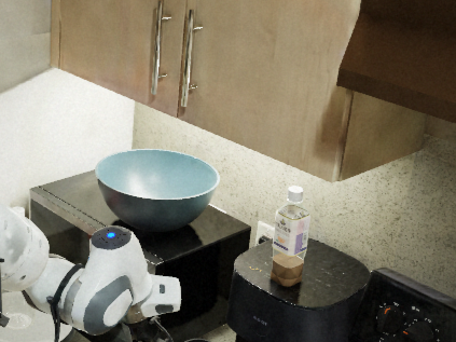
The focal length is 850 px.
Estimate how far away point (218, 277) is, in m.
2.02
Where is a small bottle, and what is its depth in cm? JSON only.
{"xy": [286, 268], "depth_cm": 174.8}
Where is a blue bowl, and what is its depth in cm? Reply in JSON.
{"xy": [157, 206], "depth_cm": 187.7}
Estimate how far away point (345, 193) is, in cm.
189.5
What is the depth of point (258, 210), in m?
2.11
